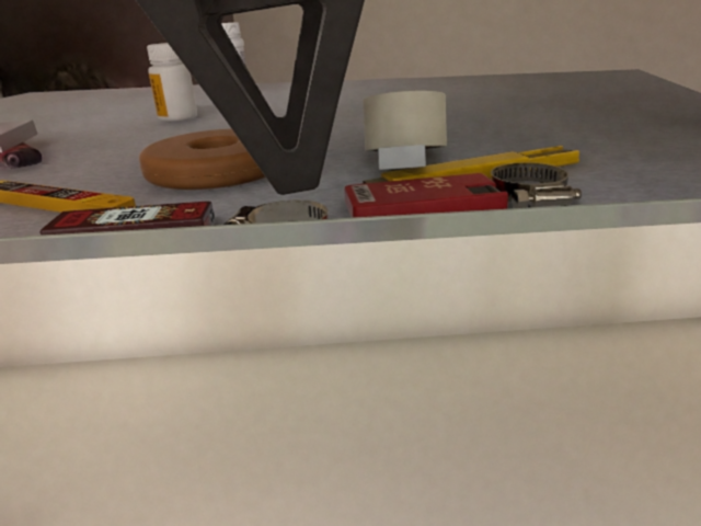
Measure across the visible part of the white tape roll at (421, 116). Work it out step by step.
Physical size ~ 4.7 cm
Opposite edges: (363, 122), (445, 118)
Size in the image = sqrt((445 - 363)**2 + (122 - 118)**2) = 82 px
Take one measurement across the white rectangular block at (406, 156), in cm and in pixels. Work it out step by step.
Physical size ~ 2.3 cm
Opposite edges: (378, 158), (424, 155)
Size in the image = sqrt((424 - 378)**2 + (158 - 155)**2) = 46 px
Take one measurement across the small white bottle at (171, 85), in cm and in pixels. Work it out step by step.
Physical size ~ 5.1 cm
Opposite edges: (167, 60), (178, 121)
Size in the image = sqrt((178 - 167)**2 + (121 - 60)**2) = 62 px
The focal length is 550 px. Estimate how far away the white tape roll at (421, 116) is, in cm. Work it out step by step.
Distance = focal length * physical size / size in the image = 550 * 4.7 / 82 = 31.5 cm
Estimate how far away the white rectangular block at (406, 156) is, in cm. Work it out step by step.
Distance = focal length * physical size / size in the image = 550 * 2.3 / 46 = 27.5 cm
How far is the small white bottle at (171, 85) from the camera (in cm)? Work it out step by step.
Distance = focal length * physical size / size in the image = 550 * 5.1 / 62 = 45.2 cm
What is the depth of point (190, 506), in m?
0.11
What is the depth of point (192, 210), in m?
0.24
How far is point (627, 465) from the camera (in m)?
0.11
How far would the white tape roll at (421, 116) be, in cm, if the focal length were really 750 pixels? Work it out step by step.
Distance = focal length * physical size / size in the image = 750 * 4.7 / 82 = 43.0 cm
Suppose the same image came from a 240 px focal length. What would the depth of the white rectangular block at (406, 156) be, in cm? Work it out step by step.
Distance = focal length * physical size / size in the image = 240 * 2.3 / 46 = 12.0 cm
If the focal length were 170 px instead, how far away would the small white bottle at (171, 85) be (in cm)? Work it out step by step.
Distance = focal length * physical size / size in the image = 170 * 5.1 / 62 = 14.0 cm
